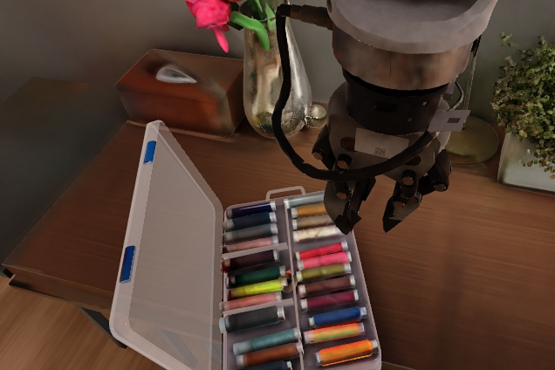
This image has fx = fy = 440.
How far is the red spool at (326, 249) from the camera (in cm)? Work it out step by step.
Actual size ≈ 6.2 cm
Endpoints: (295, 257), (347, 245)
Apparent size = √((347 - 295)² + (257 - 245)²) = 53 px
Distance from the camera = focal length × actual size / apparent size = 440 × 6.2 / 53 = 51.5 cm
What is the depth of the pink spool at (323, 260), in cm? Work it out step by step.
Actual size ≈ 6.3 cm
Endpoints: (295, 265), (350, 256)
Apparent size = √((350 - 295)² + (265 - 256)²) = 56 px
Distance from the camera = focal length × actual size / apparent size = 440 × 6.3 / 56 = 49.5 cm
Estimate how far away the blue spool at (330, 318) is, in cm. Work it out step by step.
Actual size ≈ 6.1 cm
Endpoints: (308, 323), (366, 312)
Apparent size = √((366 - 308)² + (323 - 312)²) = 59 px
Distance from the camera = focal length × actual size / apparent size = 440 × 6.1 / 59 = 45.5 cm
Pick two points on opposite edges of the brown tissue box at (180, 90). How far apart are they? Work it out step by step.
Actual size ≈ 13.3 cm
Endpoints: (176, 128), (185, 52)
Apparent size = √((185 - 176)² + (128 - 52)²) = 77 px
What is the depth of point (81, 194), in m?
0.653
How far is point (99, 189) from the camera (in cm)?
65.7
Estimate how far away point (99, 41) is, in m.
0.810
